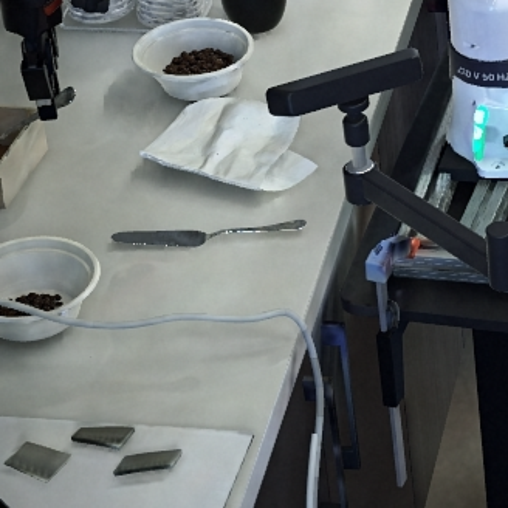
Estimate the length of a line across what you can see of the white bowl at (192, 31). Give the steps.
Physical size ≈ 14.7 cm
Edge pixels: (132, 58), (247, 58)
Size in pixels = 247 − 132 = 115 px
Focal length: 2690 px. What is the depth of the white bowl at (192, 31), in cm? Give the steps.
Depth = focal length × physical size ÷ size in pixels = 2690 × 14.7 ÷ 115 = 343.9 cm
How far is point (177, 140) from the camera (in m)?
3.306
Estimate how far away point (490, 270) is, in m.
2.695
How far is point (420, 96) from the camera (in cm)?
378.8
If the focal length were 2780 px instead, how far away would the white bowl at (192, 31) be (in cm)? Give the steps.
Depth = focal length × physical size ÷ size in pixels = 2780 × 14.7 ÷ 115 = 355.4 cm
